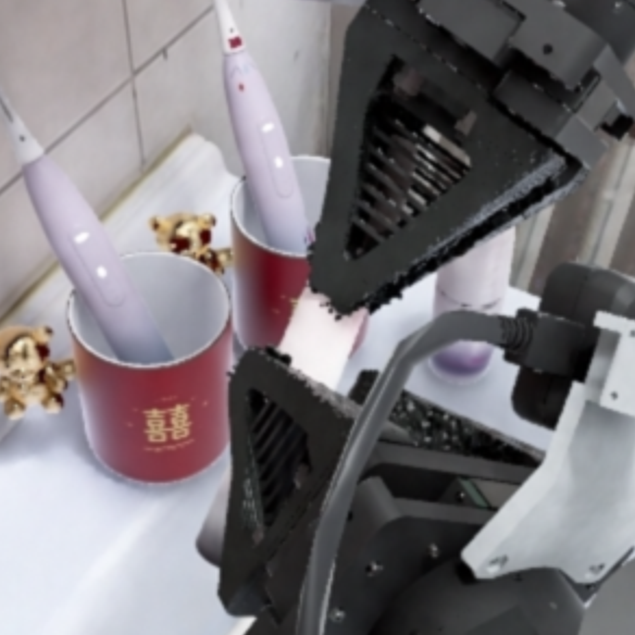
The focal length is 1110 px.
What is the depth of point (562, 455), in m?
0.252
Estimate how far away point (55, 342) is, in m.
0.652
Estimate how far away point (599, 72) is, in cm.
27.5
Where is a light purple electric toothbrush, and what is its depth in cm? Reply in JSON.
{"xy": [61, 229], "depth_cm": 52.5}
